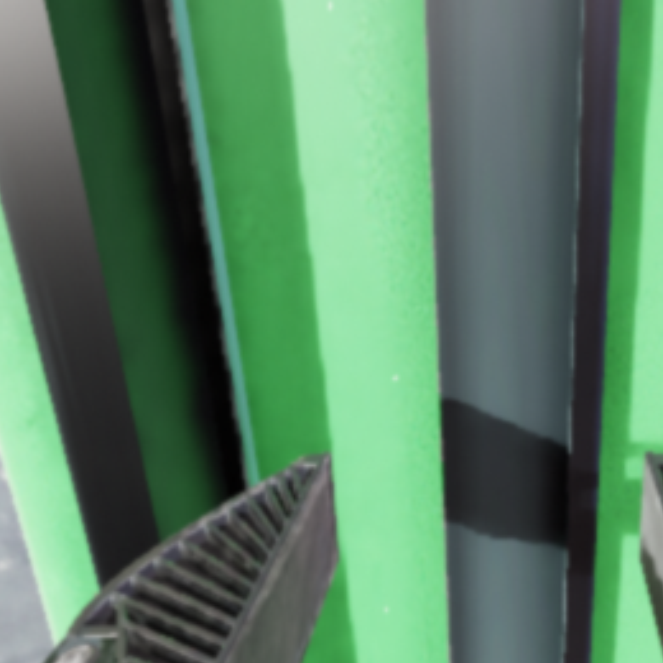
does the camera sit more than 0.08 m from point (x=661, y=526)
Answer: yes
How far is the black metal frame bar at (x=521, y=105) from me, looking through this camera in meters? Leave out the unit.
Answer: 0.134
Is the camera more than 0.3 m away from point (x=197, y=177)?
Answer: no
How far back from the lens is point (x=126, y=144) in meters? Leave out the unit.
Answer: 0.141
